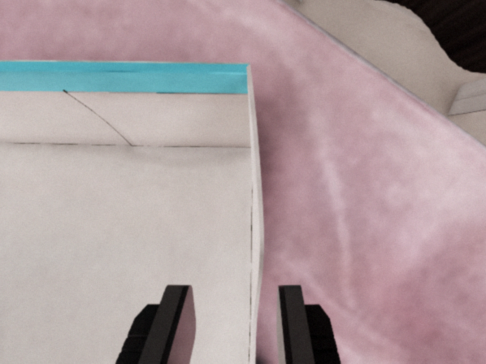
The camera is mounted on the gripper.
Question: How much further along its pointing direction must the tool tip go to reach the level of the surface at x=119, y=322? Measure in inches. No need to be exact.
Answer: 3 inches

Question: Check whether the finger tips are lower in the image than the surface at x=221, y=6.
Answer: Yes

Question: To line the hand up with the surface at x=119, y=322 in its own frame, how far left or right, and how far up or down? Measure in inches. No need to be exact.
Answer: Left: 3 inches / down: 3 inches

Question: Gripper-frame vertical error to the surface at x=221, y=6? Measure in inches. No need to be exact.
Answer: Up: 3 inches

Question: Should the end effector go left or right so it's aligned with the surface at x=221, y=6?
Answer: Left

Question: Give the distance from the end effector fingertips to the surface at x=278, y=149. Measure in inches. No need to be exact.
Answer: 7 inches

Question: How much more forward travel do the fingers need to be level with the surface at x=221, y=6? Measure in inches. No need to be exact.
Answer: 8 inches

